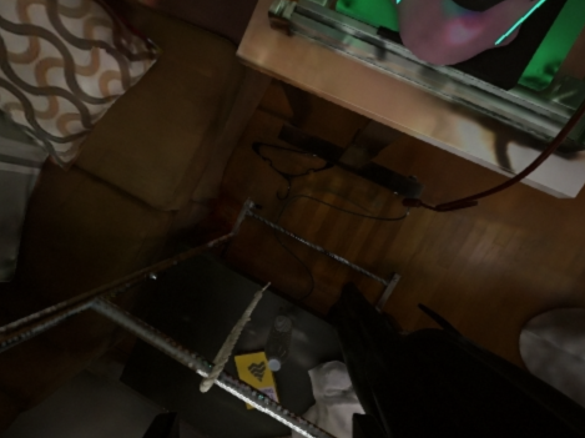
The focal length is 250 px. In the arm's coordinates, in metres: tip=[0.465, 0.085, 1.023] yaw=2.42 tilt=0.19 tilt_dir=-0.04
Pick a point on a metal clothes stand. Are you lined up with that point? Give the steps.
Metal clothes stand: pixel (82, 302)
Spot straight below the gripper: (301, 220)
Gap right in the picture ≈ -0.304 m
Gap up in the picture ≈ -0.059 m
Picture right, in the arm's axes = (cos(yaw), sin(yaw)) = (cos(2.42), sin(2.42)) = (-0.751, 0.661)
Picture up, in the arm's axes = (-sin(yaw), cos(yaw)) = (-0.661, -0.751)
Move = gap right × picture right + gap up × picture up = -0.304 × (-0.751, 0.661) + (-0.059) × (-0.661, -0.751) = (0.267, -0.157) m
Target = tip + move = (0.465, 0.085) + (0.267, -0.157) = (0.732, -0.072) m
Distance to move = √(0.267² + (-0.157)²) = 0.310 m
Lined up (within 0.02 m)? 0.310 ≥ 0.02, so no
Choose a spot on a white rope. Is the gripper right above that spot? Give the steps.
White rope: pixel (222, 360)
Spot straight below the gripper: (301, 220)
Gap right in the picture ≈ -0.101 m
Gap up in the picture ≈ -0.140 m
Picture right, in the arm's axes = (cos(yaw), sin(yaw)) = (cos(2.42), sin(2.42)) = (-0.751, 0.661)
Picture up, in the arm's axes = (-sin(yaw), cos(yaw)) = (-0.661, -0.751)
Move = gap right × picture right + gap up × picture up = -0.101 × (-0.751, 0.661) + (-0.140) × (-0.661, -0.751) = (0.168, 0.038) m
Target = tip + move = (0.465, 0.085) + (0.168, 0.038) = (0.633, 0.123) m
Distance to move = √(0.168² + 0.038²) = 0.172 m
Lined up (within 0.02 m)? 0.172 ≥ 0.02, so no
